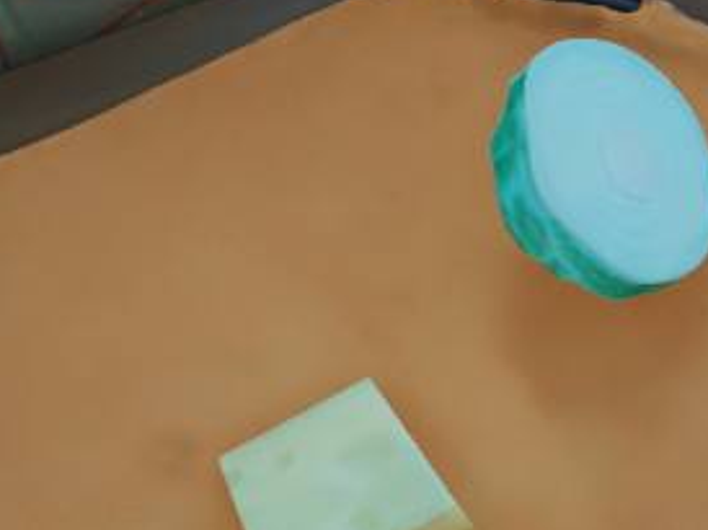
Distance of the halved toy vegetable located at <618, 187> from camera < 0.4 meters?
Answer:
Yep
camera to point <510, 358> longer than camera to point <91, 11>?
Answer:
Nope
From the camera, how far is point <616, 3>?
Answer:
0.29 meters
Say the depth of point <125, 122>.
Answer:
0.30 meters
